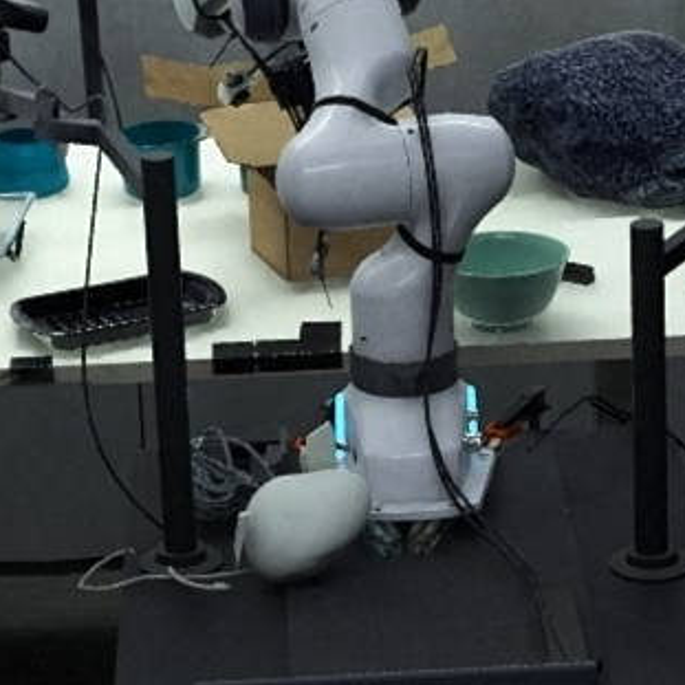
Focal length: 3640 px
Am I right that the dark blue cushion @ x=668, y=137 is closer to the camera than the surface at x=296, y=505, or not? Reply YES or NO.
NO

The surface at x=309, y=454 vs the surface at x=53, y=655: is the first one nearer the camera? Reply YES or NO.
YES

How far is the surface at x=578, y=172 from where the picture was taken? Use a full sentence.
Relative to the camera, the surface at x=578, y=172 sits at a depth of 4.74 m.

